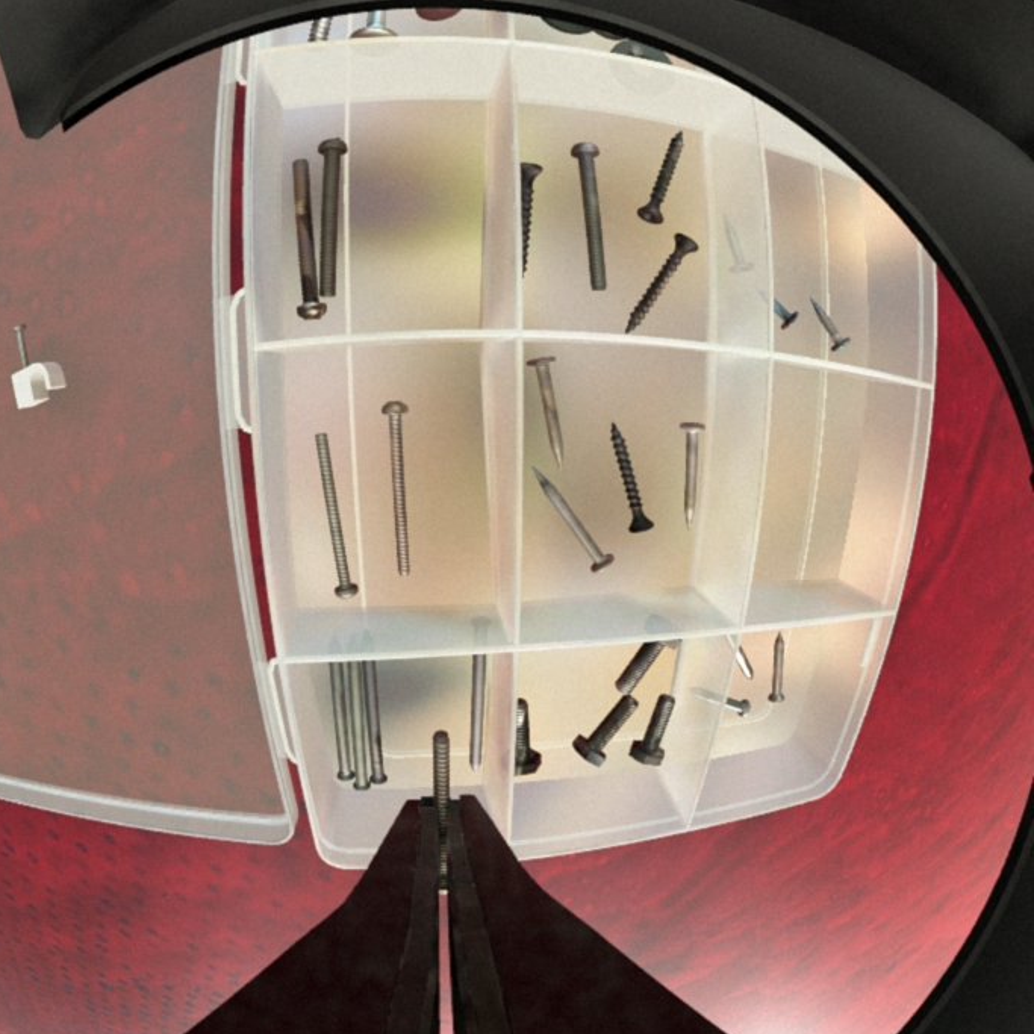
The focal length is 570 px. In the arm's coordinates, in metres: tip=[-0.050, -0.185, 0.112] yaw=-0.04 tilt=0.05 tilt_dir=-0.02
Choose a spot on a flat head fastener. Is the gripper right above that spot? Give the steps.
Flat head fastener: pixel (600, 565)
Where the gripper would land: (430, 684)
Gap right in the picture ≈ 0.039 m
Gap up in the picture ≈ 0.033 m
Picture right, in the arm's axes = (cos(yaw), sin(yaw)) = (cos(-0.04), sin(-0.04)) = (0.999, -0.040)
Picture up, in the arm's axes = (-sin(yaw), cos(yaw)) = (0.040, 0.999)
Move = gap right × picture right + gap up × picture up = 0.039 × (0.999, -0.040) + 0.033 × (0.040, 0.999) = (0.040, 0.031) m
Goal = tip + move = (-0.050, -0.185) + (0.040, 0.031) = (-0.010, -0.154) m
Length of the move = √(0.040² + 0.031²) = 0.051 m
Lined up (within 0.02 m)? 0.051 ≥ 0.02, so no
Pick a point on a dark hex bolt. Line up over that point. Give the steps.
Dark hex bolt: pixel (647, 754)
Where the gripper would land: (430, 684)
Gap right in the picture ≈ 0.058 m
Gap up in the picture ≈ -0.021 m
Picture right, in the arm's axes = (cos(yaw), sin(yaw)) = (cos(-0.04), sin(-0.04)) = (0.999, -0.040)
Picture up, in the arm's axes = (-sin(yaw), cos(yaw)) = (0.040, 0.999)
Move = gap right × picture right + gap up × picture up = 0.058 × (0.999, -0.040) + (-0.021) × (0.040, 0.999) = (0.057, -0.023) m
Goal = tip + move = (-0.050, -0.185) + (0.057, -0.023) = (0.007, -0.208) m
Length of the move = √(0.057² + (-0.023)²) = 0.061 m
Lined up before the move (within 0.02 m)? 0.061 ≥ 0.02, so no
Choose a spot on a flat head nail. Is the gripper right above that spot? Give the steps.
Flat head nail: pixel (556, 438)
Where the gripper would land: (430, 684)
Gap right in the picture ≈ 0.028 m
Gap up in the picture ≈ 0.060 m
Picture right, in the arm's axes = (cos(yaw), sin(yaw)) = (cos(-0.04), sin(-0.04)) = (0.999, -0.040)
Picture up, in the arm's axes = (-sin(yaw), cos(yaw)) = (0.040, 0.999)
Move = gap right × picture right + gap up × picture up = 0.028 × (0.999, -0.040) + 0.060 × (0.040, 0.999) = (0.030, 0.059) m
Goal = tip + move = (-0.050, -0.185) + (0.030, 0.059) = (-0.020, -0.126) m
Length of the move = √(0.030² + 0.059²) = 0.066 m
Lined up (within 0.02 m)? 0.066 ≥ 0.02, so no
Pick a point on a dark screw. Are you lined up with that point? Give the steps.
Dark screw: pixel (659, 283)
Where the gripper would land: (430, 684)
Gap right in the picture ≈ 0.050 m
Gap up in the picture ≈ 0.096 m
Picture right, in the arm's axes = (cos(yaw), sin(yaw)) = (cos(-0.04), sin(-0.04)) = (0.999, -0.040)
Picture up, in the arm's axes = (-sin(yaw), cos(yaw)) = (0.040, 0.999)
Move = gap right × picture right + gap up × picture up = 0.050 × (0.999, -0.040) + 0.096 × (0.040, 0.999) = (0.054, 0.094) m
Goal = tip + move = (-0.050, -0.185) + (0.054, 0.094) = (0.004, -0.091) m
Length of the move = √(0.054² + 0.094²) = 0.108 m
Lined up (within 0.02 m)? 0.108 ≥ 0.02, so no
